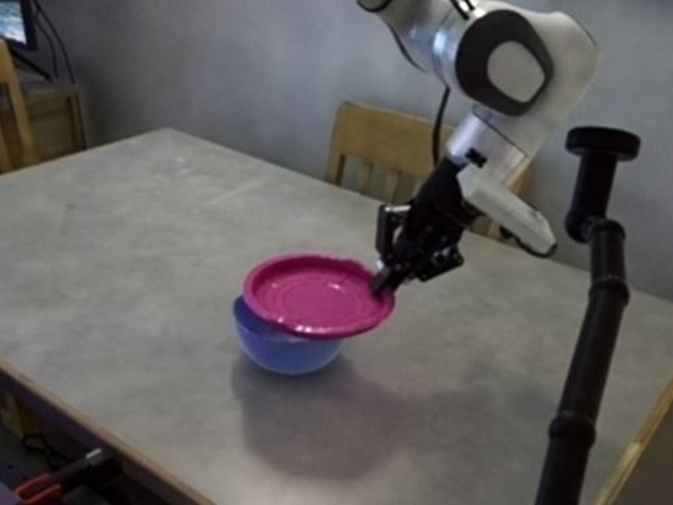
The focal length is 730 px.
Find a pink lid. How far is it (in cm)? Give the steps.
Position in the image: (302, 299)
Edge pixels: (243, 296), (395, 296)
Size in the image = 395 − 243 = 152 px
Physical size ≈ 17.5 cm
Depth = focal length × physical size / size in the image = 730 × 17.5 / 152 = 84.0 cm
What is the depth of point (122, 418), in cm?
81.9
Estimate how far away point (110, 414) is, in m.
0.824
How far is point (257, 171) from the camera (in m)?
1.465
